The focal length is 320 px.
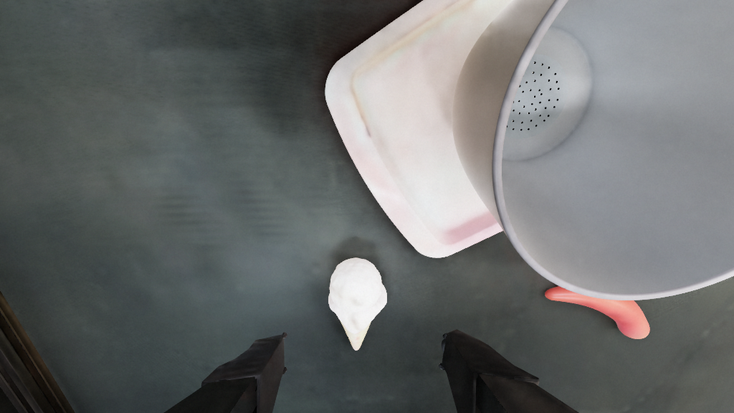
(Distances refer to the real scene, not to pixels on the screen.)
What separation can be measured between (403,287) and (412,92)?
5.75 inches

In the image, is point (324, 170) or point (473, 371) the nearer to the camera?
point (473, 371)

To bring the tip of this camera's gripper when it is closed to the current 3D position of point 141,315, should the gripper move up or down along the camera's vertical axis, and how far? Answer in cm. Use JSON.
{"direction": "down", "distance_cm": 3.9}

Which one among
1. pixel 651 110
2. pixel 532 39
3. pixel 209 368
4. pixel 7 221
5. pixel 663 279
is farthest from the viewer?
pixel 209 368

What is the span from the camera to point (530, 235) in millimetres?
144

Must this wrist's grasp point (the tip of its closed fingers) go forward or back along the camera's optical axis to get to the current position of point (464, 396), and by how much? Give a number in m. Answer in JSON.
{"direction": "back", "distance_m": 0.023}

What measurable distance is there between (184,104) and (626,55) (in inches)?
9.71

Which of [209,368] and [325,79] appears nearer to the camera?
[325,79]

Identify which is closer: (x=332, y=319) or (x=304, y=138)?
(x=304, y=138)

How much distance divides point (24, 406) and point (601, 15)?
1.608ft

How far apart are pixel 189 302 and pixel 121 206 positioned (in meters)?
0.087

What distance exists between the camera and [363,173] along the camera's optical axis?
0.201 m

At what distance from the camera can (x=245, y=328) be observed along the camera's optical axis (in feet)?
0.866

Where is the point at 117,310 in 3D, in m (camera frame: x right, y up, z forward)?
(-0.196, -0.081, 0.251)

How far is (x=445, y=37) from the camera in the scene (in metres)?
0.181

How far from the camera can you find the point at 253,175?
211 millimetres

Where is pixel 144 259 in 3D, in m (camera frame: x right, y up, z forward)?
(-0.162, -0.039, 0.234)

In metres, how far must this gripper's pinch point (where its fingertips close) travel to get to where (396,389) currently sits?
0.226

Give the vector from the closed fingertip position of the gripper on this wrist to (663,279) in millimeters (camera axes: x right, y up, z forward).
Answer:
(115, 19, 8)

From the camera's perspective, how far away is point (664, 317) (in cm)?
27.6

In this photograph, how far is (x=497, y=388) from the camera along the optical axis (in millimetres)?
78

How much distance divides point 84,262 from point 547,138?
331 mm

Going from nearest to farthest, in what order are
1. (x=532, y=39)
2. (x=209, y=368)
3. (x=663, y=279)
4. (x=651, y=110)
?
(x=532, y=39)
(x=663, y=279)
(x=651, y=110)
(x=209, y=368)

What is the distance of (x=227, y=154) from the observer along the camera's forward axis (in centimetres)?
20.5

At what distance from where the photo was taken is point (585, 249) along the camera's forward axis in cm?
14.3

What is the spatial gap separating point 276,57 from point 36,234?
0.209 metres

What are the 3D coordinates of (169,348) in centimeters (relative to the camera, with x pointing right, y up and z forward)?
(-16.6, -11.9, 27.0)
